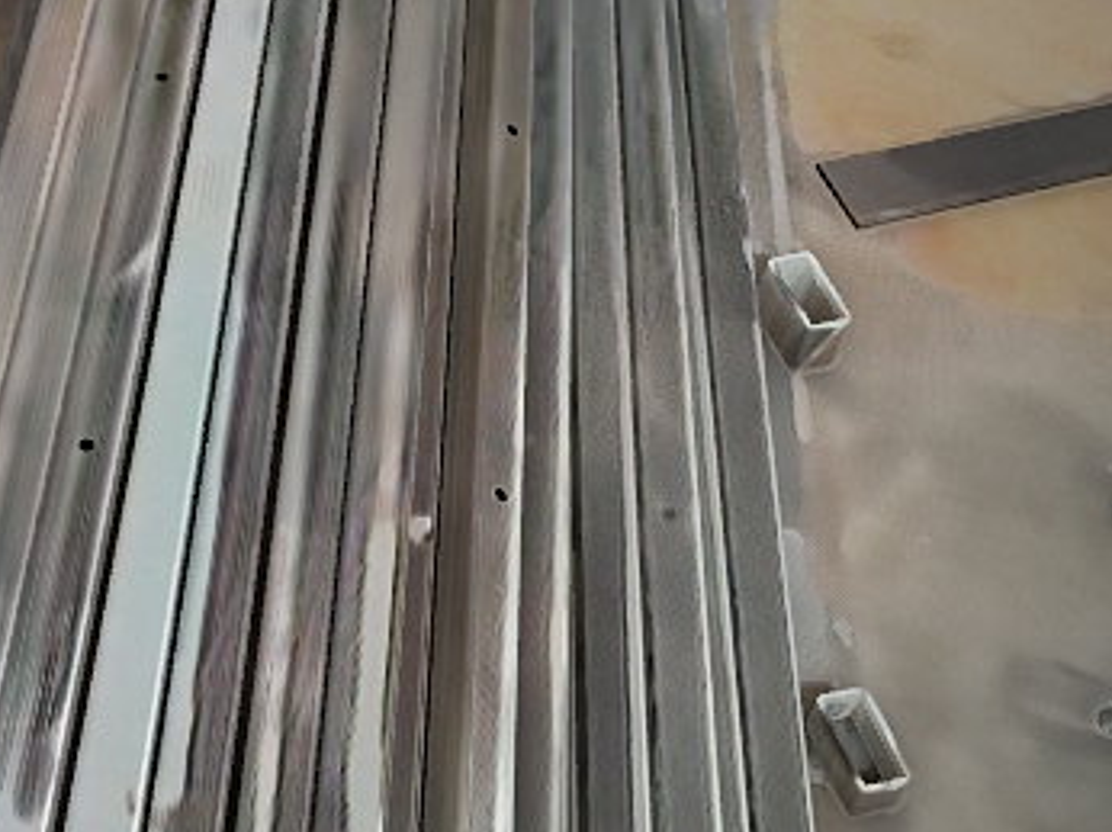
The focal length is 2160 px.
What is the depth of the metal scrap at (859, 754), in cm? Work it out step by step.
True size ≈ 3.1 cm
Opposite edges: (830, 694), (887, 809)
Apparent size = √((887 − 830)² + (809 − 694)²) = 128 px
Distance from the camera = focal length × true size / apparent size = 2160 × 3.1 / 128 = 52.3 cm
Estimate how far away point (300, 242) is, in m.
0.579
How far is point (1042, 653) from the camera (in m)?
0.579
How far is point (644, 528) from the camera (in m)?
0.561
